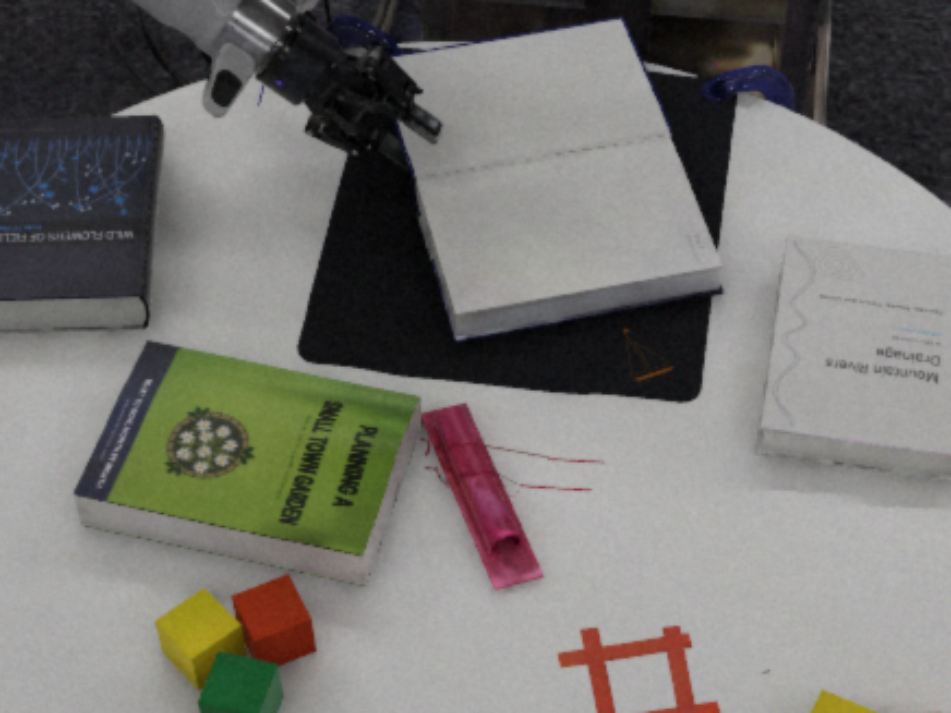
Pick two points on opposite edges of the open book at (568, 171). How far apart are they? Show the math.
True size ≈ 26.0 cm
Edge pixels: (414, 200), (678, 152)
Size in the image = sqrt((678 - 414)^2 + (200 - 152)^2) = 268 px
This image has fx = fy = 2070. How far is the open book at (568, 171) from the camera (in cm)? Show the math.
Distance from the camera = focal length * true size / size in the image = 2070 * 26.0 / 268 = 200.8 cm
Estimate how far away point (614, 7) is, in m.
2.441
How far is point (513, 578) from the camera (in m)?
1.741
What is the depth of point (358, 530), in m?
1.717
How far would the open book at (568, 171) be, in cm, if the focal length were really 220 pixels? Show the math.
Distance from the camera = focal length * true size / size in the image = 220 * 26.0 / 268 = 21.3 cm
